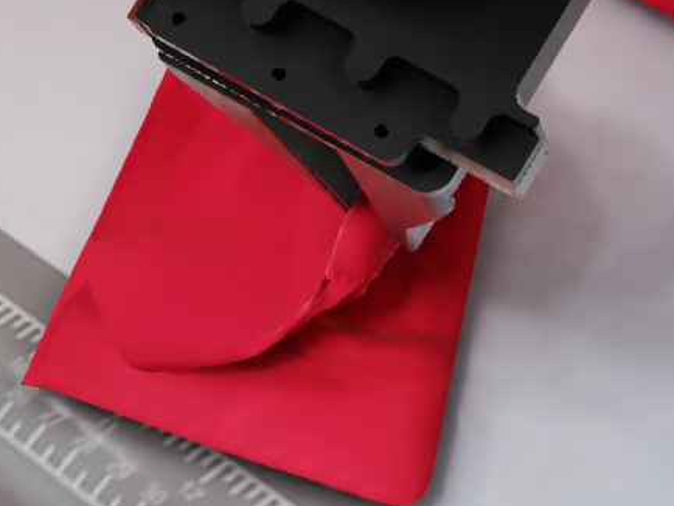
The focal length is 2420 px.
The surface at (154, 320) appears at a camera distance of 487 millimeters.
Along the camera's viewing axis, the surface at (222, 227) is 506 millimeters out.
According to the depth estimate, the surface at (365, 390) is 475 millimeters from the camera.
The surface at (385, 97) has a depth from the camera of 387 millimeters.
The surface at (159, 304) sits 490 millimeters from the camera.
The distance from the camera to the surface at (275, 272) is 491 millimeters.
